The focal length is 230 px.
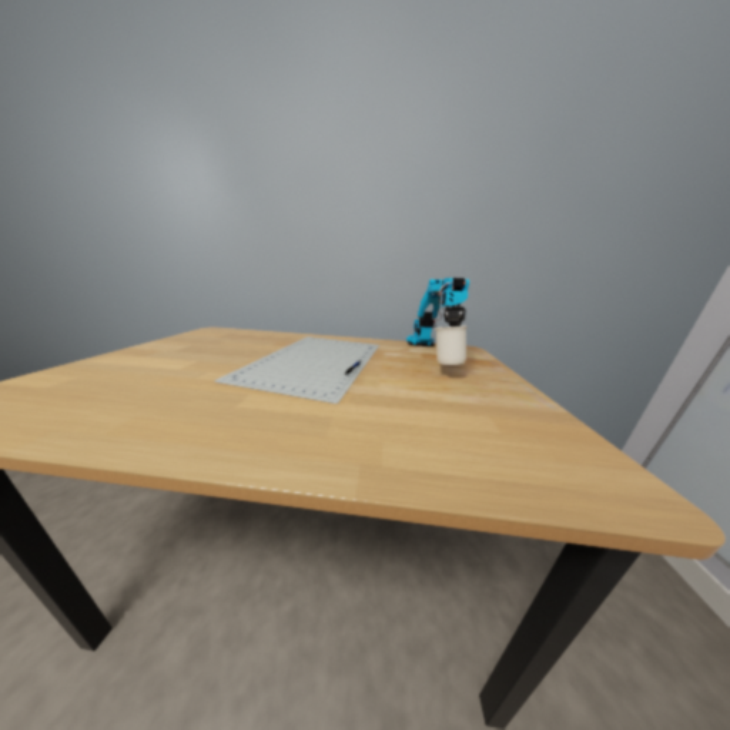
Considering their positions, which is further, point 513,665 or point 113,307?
point 113,307

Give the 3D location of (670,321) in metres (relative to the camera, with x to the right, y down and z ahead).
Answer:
(1.234, -0.175, 0.911)

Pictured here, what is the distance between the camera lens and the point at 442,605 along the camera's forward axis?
2.441ft

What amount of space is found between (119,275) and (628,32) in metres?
2.259

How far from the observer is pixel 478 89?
0.767 m

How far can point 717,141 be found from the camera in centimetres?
72.4

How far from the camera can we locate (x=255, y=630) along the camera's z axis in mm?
670

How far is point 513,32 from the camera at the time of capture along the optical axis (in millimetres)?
711

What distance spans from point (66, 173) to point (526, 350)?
7.664 feet

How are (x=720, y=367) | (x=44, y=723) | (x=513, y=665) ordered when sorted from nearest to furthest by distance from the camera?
1. (x=513, y=665)
2. (x=44, y=723)
3. (x=720, y=367)

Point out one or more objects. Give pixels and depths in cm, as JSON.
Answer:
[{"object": "cutting mat", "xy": [322, 381], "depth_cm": 54.8}]

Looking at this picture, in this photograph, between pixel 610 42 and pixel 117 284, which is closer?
pixel 610 42

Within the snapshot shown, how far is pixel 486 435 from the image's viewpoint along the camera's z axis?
389mm

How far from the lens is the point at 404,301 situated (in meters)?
1.045

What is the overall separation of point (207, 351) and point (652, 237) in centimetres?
161.6

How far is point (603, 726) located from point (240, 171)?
2084 mm

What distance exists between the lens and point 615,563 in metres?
0.311

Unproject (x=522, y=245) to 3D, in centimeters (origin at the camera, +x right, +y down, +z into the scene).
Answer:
(62.8, -47.5, 90.1)
